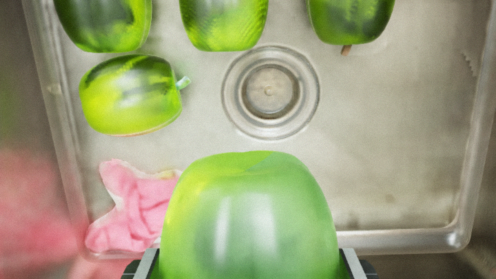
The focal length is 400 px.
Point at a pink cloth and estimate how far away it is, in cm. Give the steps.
Pixel: (130, 198)
Opposite edges: (124, 252), (140, 171)
Apparent size = sqrt((140 - 124)^2 + (252 - 171)^2) = 83 px
True size ≈ 10.8 cm
Depth = focal length * true size / apparent size = 400 * 10.8 / 83 = 52.0 cm
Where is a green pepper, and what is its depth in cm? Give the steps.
Pixel: (137, 99)
Opposite edges: (81, 104), (186, 85)
Apparent size = sqrt((186 - 81)^2 + (104 - 85)^2) = 107 px
True size ≈ 10.6 cm
Depth = focal length * true size / apparent size = 400 * 10.6 / 107 = 39.6 cm
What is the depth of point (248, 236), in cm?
15.1
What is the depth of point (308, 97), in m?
0.473
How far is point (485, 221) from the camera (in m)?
0.467
